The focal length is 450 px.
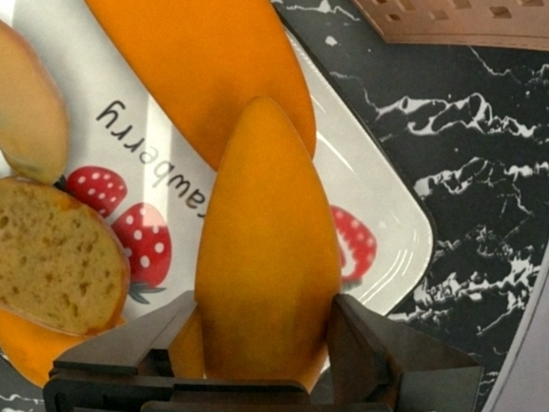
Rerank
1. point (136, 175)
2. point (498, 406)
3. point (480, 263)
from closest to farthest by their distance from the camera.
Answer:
point (136, 175) < point (480, 263) < point (498, 406)

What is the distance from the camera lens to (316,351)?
15.9 centimetres

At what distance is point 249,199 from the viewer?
0.140m

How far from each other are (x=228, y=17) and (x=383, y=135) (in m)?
0.138

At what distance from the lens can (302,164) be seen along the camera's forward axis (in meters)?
0.151

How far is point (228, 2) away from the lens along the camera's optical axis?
0.603 ft

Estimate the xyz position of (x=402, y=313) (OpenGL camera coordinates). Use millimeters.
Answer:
(103, -85, -340)

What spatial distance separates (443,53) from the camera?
0.911ft

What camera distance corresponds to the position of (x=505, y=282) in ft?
1.212

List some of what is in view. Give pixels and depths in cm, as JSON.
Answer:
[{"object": "pointed bread roll", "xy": [242, 264], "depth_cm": 13.9}, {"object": "curved tan food", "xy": [35, 138], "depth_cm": 18.9}, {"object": "bread slice", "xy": [72, 248], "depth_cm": 21.2}]

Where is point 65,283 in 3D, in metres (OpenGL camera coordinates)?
(-0.104, -0.038, -0.204)

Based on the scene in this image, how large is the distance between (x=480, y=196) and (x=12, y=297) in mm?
322

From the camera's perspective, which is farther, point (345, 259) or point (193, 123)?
point (345, 259)

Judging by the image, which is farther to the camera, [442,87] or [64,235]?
[442,87]

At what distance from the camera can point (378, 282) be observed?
0.315 m

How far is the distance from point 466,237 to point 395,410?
272 millimetres

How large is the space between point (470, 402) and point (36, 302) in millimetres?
187

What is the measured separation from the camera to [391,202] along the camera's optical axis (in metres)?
0.294
